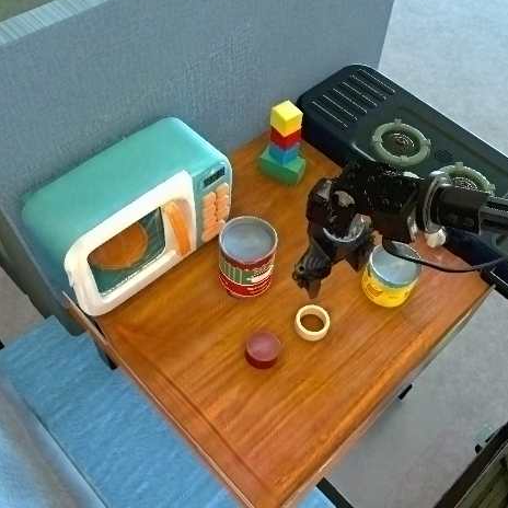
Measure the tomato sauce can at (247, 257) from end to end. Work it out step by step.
Actual span ≈ 10.1 cm
Endpoints: (247, 216), (247, 296)
Span in pixels = 296 - 216 = 80 px
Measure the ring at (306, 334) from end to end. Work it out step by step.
Actual span ≈ 4.3 cm
Endpoints: (312, 305), (312, 340)
Span in pixels = 340 - 305 = 35 px
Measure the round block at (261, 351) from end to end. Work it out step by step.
Actual span ≈ 4.5 cm
Endpoints: (257, 368), (266, 331)
Span in pixels = sqrt((266 - 257)^2 + (368 - 331)^2) = 38 px
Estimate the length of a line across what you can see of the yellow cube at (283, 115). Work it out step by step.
Actual span ≈ 4.5 cm
Endpoints: (274, 106), (298, 130)
Span in pixels = sqrt((298 - 274)^2 + (130 - 106)^2) = 34 px
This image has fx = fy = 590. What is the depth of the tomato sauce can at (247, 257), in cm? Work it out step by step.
Distance from the camera = focal length * actual span / span in pixels = 590 * 10.1 / 80 = 74.5 cm
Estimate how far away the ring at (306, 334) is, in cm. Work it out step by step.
Distance from the camera = focal length * actual span / span in pixels = 590 * 4.3 / 35 = 72.5 cm
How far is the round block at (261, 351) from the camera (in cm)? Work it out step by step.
Distance from the camera = focal length * actual span / span in pixels = 590 * 4.5 / 38 = 69.9 cm
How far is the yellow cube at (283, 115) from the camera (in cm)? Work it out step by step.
Distance from the camera = focal length * actual span / span in pixels = 590 * 4.5 / 34 = 78.1 cm
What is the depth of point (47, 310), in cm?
101.2
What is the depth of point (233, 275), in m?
0.707
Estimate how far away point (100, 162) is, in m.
0.650
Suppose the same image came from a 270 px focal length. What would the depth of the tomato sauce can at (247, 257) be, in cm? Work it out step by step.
Distance from the camera = focal length * actual span / span in pixels = 270 * 10.1 / 80 = 34.1 cm
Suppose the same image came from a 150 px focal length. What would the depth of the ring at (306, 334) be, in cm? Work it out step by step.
Distance from the camera = focal length * actual span / span in pixels = 150 * 4.3 / 35 = 18.4 cm
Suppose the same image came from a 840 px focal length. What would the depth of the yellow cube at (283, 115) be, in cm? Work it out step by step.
Distance from the camera = focal length * actual span / span in pixels = 840 * 4.5 / 34 = 111.2 cm
